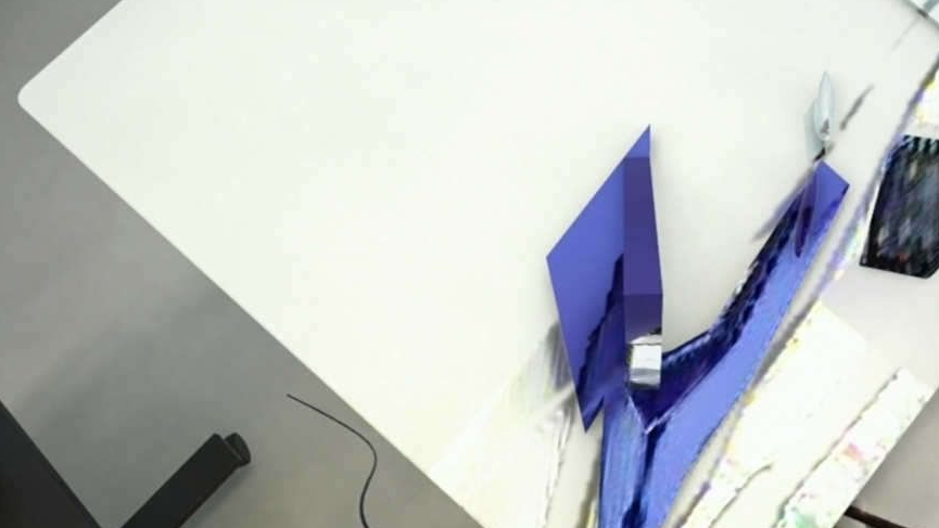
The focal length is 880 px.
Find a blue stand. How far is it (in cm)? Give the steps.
Position in the image: (674, 401)
Edges: (553, 291), (744, 389)
Size in the image = √((744 − 553)² + (389 − 291)²) = 215 px
True size ≈ 14.8 cm
Distance from the camera = focal length × true size ÷ size in the image = 880 × 14.8 ÷ 215 = 60.6 cm
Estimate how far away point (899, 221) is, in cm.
64.2
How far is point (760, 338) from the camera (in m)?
0.603
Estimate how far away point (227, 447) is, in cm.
143.5
